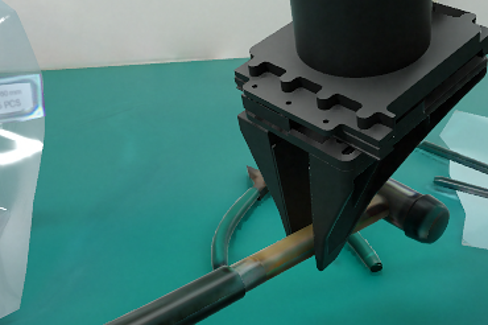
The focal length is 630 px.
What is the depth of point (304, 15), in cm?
24.5
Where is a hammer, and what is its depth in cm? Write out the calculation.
Position in the image: (178, 311)
Opposite edges: (208, 273), (224, 307)
Apparent span = √((224 - 208)² + (307 - 273)²) = 38 px
True span ≈ 1.6 cm
Distance from the camera = focal length · true span / apparent span = 630 · 1.6 / 38 = 26.5 cm
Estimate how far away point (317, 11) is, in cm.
23.8
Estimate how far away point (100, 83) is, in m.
0.714
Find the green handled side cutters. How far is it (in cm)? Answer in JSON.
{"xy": [235, 209], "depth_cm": 46.7}
